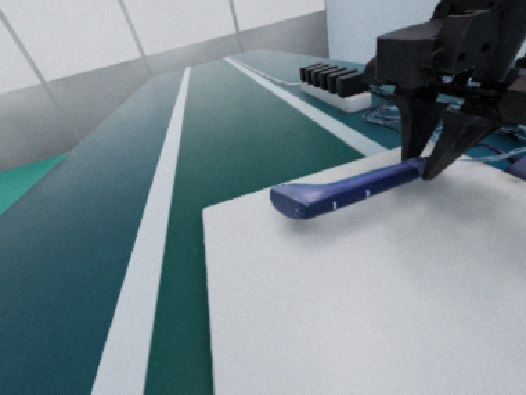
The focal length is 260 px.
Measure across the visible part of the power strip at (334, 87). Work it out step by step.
Real size ≈ 9.2 cm
Edges: (331, 105), (338, 68)
Size in the image = √((338 − 331)² + (105 − 68)²) = 38 px
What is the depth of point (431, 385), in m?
0.146
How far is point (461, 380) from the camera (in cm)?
14.5
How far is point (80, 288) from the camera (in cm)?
29.3
